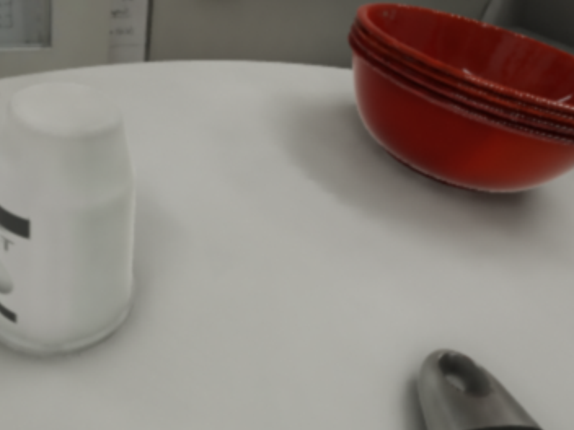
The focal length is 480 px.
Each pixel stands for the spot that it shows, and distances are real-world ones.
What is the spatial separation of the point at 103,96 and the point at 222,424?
96mm

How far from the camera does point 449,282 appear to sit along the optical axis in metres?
0.218

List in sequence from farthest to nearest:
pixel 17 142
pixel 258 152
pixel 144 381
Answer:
pixel 258 152 > pixel 144 381 > pixel 17 142

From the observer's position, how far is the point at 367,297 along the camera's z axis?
0.640ft

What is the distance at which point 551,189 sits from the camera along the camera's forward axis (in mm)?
326

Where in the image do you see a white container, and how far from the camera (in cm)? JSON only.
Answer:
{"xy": [46, 293], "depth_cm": 12.3}

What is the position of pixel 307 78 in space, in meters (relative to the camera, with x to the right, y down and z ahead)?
(0.015, -0.109, 0.374)

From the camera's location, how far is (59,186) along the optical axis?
10.7 cm

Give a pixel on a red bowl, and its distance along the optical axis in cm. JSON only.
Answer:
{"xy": [555, 90], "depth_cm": 32.9}

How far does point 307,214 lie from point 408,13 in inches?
7.54

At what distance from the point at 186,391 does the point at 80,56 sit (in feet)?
4.563

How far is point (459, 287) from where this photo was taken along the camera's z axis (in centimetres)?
21.7

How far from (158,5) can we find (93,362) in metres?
1.623

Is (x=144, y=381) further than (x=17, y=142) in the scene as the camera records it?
Yes

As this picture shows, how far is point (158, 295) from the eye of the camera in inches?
6.46

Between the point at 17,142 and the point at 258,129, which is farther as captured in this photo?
the point at 258,129

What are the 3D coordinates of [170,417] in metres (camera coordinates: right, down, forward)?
(-0.033, 0.055, 0.133)

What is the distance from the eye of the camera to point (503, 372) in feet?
0.608

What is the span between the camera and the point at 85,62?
132.1 cm
